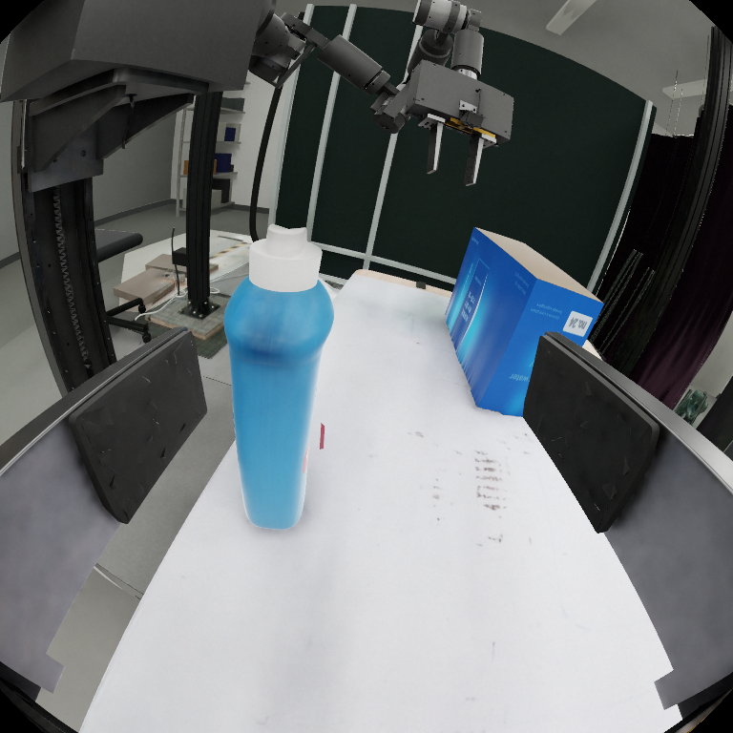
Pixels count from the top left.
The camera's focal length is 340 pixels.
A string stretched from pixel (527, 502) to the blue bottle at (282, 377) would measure two hundred sixty-two millimetres.
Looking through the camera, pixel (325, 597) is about one hundred eighty-three millimetres away.
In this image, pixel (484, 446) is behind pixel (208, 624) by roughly one hundred eighty-two millimetres.
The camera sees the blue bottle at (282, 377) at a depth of one hundred forty millimetres.
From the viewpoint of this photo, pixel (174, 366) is sixty-eight millimetres away.
